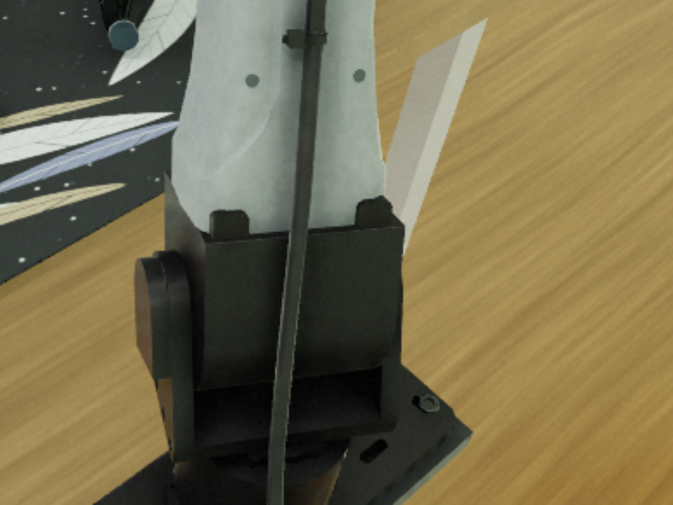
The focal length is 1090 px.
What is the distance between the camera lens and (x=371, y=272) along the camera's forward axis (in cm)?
35.5

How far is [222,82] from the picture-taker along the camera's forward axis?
32.3 centimetres

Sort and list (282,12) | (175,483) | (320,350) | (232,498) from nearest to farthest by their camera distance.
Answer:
1. (282,12)
2. (320,350)
3. (232,498)
4. (175,483)

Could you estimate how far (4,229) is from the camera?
0.546 meters

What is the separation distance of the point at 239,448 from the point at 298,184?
0.105m

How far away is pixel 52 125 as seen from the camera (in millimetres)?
604

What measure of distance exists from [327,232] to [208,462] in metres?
0.100

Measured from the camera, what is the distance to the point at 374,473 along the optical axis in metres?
0.463

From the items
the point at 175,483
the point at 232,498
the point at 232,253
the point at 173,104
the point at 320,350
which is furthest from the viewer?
the point at 173,104

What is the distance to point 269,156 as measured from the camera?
330 mm

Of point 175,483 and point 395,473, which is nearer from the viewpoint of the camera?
point 175,483

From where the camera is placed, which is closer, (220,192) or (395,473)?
(220,192)

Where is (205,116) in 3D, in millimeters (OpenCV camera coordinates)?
(-41, -42, 336)

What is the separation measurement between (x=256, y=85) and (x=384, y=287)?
0.082 meters

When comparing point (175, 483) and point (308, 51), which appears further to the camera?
point (175, 483)

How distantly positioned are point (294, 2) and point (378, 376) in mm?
142

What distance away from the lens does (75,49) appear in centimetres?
65.2

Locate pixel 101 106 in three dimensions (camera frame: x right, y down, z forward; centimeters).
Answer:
(-13.5, -8.4, 62.2)

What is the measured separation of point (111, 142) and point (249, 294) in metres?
0.287

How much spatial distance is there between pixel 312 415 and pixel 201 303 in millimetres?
69

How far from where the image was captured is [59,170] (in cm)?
58.1

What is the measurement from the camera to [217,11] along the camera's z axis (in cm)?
32.3

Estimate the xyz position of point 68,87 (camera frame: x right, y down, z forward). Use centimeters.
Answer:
(-15.6, -9.6, 62.7)
